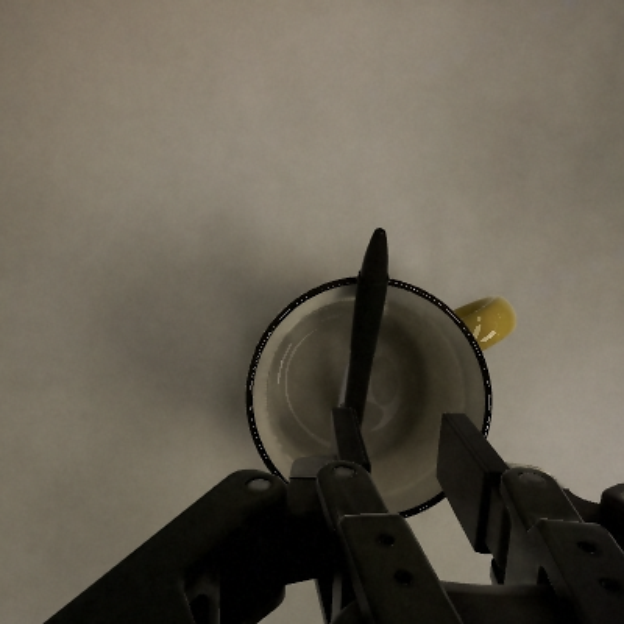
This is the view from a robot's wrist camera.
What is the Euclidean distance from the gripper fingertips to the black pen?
6.1 centimetres
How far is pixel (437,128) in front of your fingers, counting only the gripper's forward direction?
17.2 centimetres
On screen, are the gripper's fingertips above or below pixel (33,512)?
above
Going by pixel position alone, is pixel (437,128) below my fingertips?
no
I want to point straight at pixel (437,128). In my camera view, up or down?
up
